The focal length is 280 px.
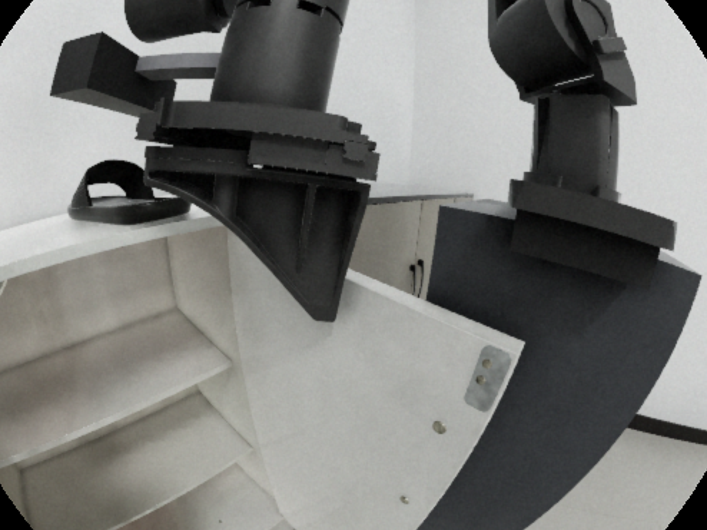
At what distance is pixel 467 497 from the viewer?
158 millimetres

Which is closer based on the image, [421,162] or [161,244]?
[161,244]

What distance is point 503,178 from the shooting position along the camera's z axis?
101.0 cm

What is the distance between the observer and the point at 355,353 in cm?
16.4

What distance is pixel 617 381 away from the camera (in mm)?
89

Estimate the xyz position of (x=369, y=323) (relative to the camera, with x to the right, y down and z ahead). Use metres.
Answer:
(0.009, 0.031, 0.150)

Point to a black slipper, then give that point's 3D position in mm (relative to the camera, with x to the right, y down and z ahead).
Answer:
[113, 169], at (-310, -124, 261)

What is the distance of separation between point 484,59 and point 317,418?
134.5 cm

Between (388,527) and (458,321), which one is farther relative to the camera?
(388,527)

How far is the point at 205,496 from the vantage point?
1.637 ft

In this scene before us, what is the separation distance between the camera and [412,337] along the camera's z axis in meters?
0.131

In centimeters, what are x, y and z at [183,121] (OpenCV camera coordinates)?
(-6.1, -5.2, 8.1)

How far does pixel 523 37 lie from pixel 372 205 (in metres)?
0.382

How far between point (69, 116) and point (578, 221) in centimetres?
63.0

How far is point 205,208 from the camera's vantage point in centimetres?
10.8

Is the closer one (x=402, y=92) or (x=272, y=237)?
(x=272, y=237)

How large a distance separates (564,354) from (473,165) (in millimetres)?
1143

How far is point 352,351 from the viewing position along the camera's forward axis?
0.543ft
